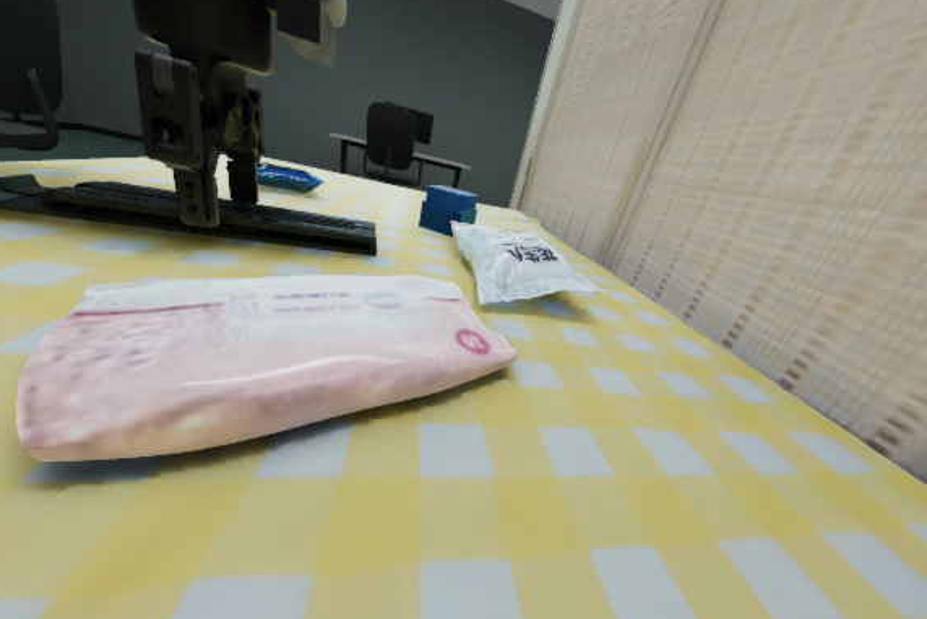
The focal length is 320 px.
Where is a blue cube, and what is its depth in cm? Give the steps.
Position in the image: (435, 212)
Opposite edges: (422, 203), (475, 219)
Apparent size = sqrt((475 - 422)**2 + (219 - 203)**2) = 55 px
True size ~ 8.1 cm
Depth = focal length * true size / apparent size = 320 * 8.1 / 55 = 47.1 cm
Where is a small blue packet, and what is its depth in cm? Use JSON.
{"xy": [291, 176], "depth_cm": 46.1}
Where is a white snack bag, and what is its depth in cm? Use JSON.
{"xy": [491, 255], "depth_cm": 29.7}
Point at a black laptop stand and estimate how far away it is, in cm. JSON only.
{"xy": [250, 223], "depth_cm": 26.3}
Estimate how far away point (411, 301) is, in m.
0.179
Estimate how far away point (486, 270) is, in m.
0.284
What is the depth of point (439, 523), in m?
0.102
